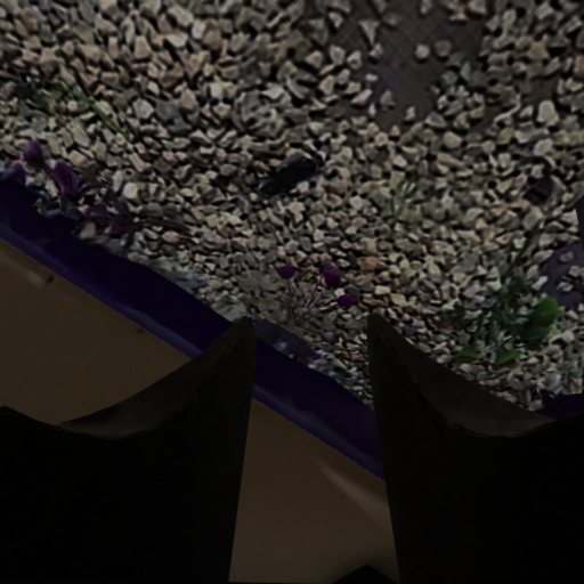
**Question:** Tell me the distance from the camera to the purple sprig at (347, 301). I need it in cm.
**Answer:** Roughly 17.3 cm from the viewpoint.

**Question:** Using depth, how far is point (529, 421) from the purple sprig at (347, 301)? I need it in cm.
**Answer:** ~10.7 cm

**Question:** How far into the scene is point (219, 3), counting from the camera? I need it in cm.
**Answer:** Looks like 12.8 cm.

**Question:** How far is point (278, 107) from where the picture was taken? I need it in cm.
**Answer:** Somewhere near 14.0 cm.

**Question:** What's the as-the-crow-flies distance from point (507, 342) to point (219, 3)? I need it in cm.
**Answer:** Best guess: 14.1 cm.

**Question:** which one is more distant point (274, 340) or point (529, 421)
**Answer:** Point (274, 340), I'd say.

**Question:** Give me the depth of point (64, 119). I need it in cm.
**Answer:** It's roughly 14.5 cm from the lens.

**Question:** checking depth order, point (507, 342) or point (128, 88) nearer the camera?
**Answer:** The nearer one is point (128, 88).

